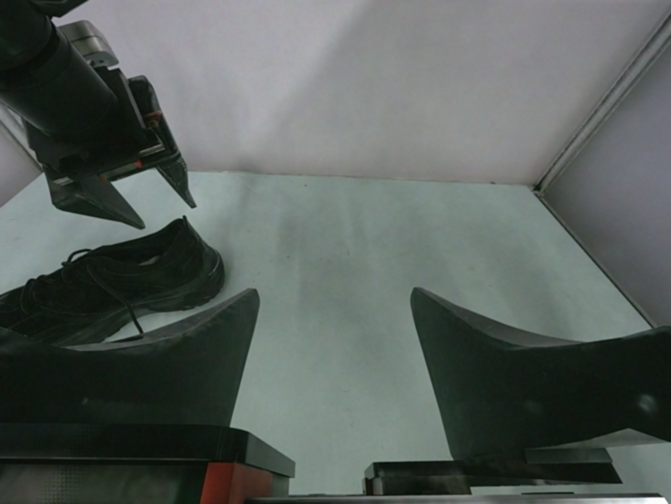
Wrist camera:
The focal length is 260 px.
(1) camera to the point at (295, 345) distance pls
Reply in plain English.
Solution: The image puts the point at (295, 345) at a depth of 35.3 cm.
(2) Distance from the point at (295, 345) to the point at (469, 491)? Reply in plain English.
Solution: A string stretched from the point at (469, 491) to the point at (295, 345) would measure 31.0 cm.
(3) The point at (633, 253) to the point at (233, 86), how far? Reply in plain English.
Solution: Going straight from the point at (633, 253) to the point at (233, 86) covers 82.7 cm.
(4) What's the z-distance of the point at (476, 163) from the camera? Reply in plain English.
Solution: The distance between the lens and the point at (476, 163) is 64.6 cm.
